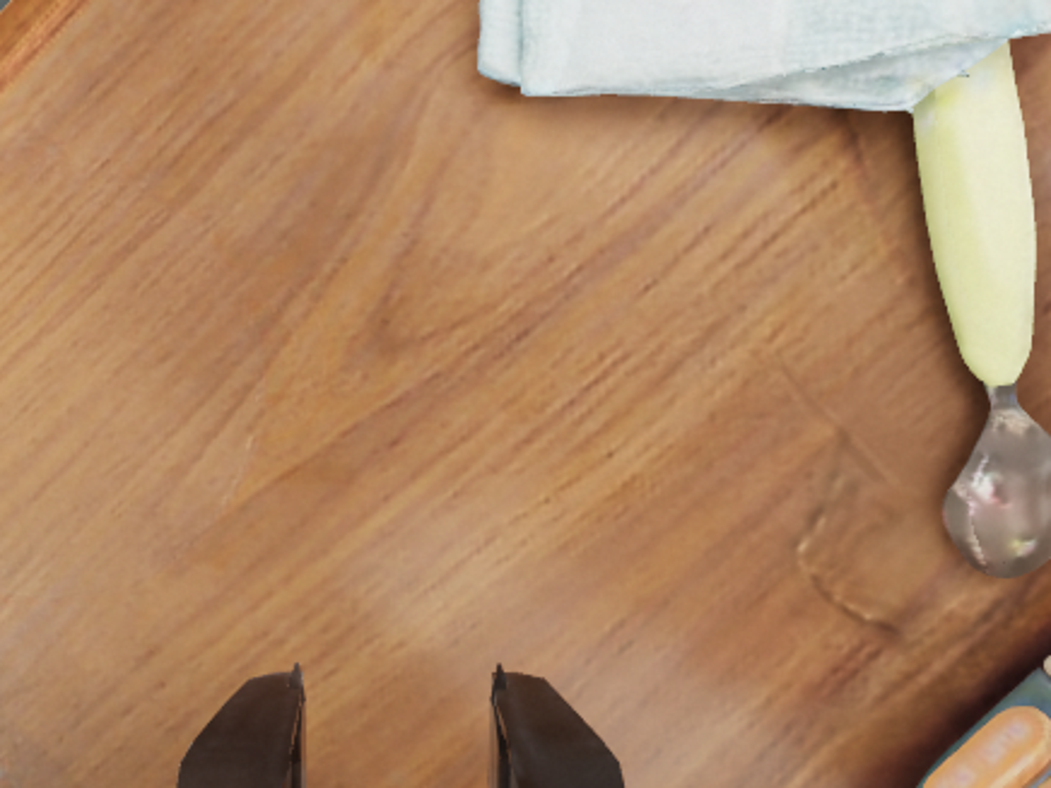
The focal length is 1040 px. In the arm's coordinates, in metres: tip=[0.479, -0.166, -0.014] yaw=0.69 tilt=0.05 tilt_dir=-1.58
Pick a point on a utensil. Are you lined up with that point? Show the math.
Utensil: pixel (967, 128)
Where the gripper would land: (401, 580)
Gap right in the picture: about 0.130 m
Gap up in the picture: about 0.114 m
Picture right, in the arm's axes = (cos(yaw), sin(yaw)) = (cos(0.69), sin(0.69)) = (0.771, 0.637)
Picture up, in the arm's axes = (-sin(yaw), cos(yaw)) = (-0.637, 0.771)
Move = gap right * picture right + gap up * picture up = 0.130 * (0.771, 0.637) + 0.114 * (-0.637, 0.771) = (0.028, 0.171) m
New position = tip + move = (0.479, -0.166) + (0.028, 0.171) = (0.507, 0.005) m
Distance to move = sqrt(0.028^2 + 0.171^2) = 0.173 m
Lined up (within 0.02 m)? 0.173 >= 0.02, so no
